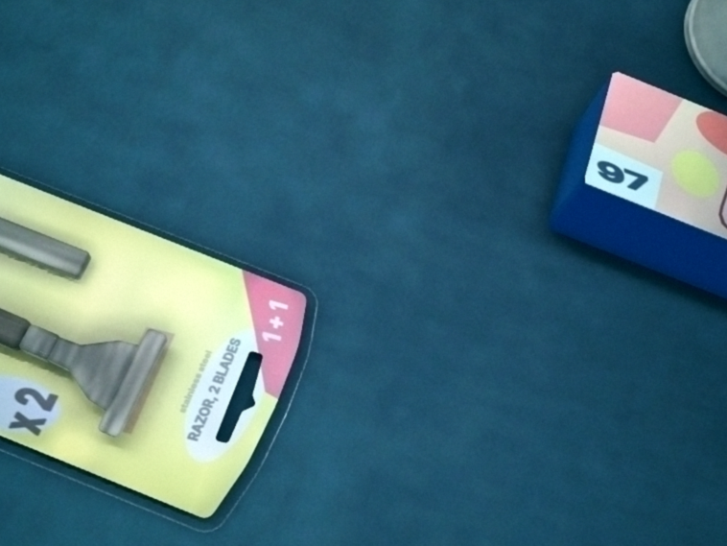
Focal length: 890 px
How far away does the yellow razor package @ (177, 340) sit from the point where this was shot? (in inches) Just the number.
13.5
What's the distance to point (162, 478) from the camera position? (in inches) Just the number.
12.8
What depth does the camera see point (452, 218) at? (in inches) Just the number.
14.8
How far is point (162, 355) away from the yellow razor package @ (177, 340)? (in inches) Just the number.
0.3
